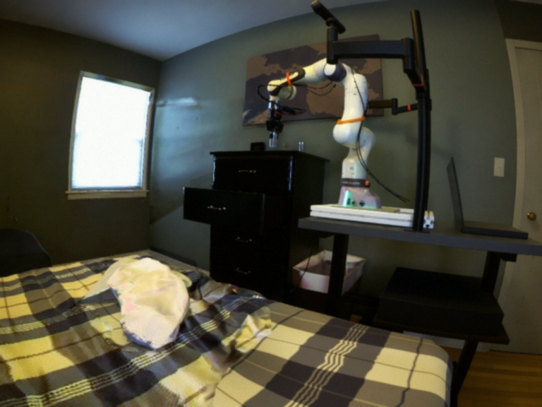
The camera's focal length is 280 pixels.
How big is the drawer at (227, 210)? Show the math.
Real size ~ 62.5 cm
Edges: (183, 206), (286, 216)
Apparent size = sqrt((286 - 183)**2 + (216 - 206)**2) = 103 px
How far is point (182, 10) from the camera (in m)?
1.920
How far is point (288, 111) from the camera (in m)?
1.559
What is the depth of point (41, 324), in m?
0.524
